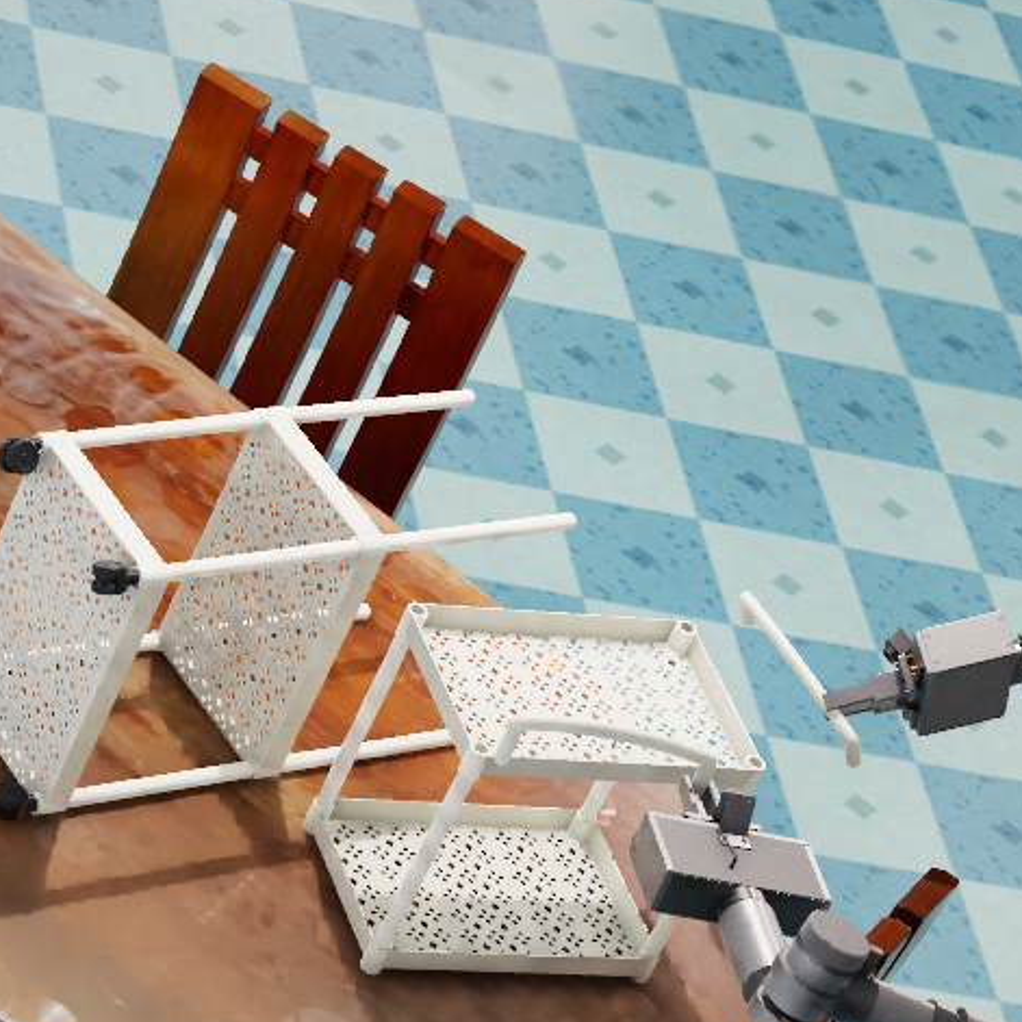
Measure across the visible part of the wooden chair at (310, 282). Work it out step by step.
Actual size ≈ 39.3 cm
Endpoints: (154, 188), (467, 377)
Apparent size = √((467 − 154)² + (377 − 188)²) = 366 px
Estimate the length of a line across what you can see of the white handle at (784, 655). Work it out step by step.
Actual size ≈ 19.3 cm
Endpoints: (740, 596), (861, 760)
Apparent size = √((861 − 740)² + (760 − 596)²) = 204 px
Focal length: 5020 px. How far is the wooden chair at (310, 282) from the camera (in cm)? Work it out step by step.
Depth = focal length × actual size ÷ apparent size = 5020 × 39.3 ÷ 366 = 539.0 cm
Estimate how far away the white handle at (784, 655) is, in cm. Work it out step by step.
Depth = focal length × actual size ÷ apparent size = 5020 × 19.3 ÷ 204 = 474.9 cm
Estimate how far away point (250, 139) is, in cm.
523.6
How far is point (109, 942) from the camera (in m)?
4.49
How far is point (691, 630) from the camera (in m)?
4.66
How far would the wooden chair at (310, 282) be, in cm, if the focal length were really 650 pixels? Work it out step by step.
Depth = focal length × actual size ÷ apparent size = 650 × 39.3 ÷ 366 = 69.8 cm
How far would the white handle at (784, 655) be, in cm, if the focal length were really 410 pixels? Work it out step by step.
Depth = focal length × actual size ÷ apparent size = 410 × 19.3 ÷ 204 = 38.8 cm
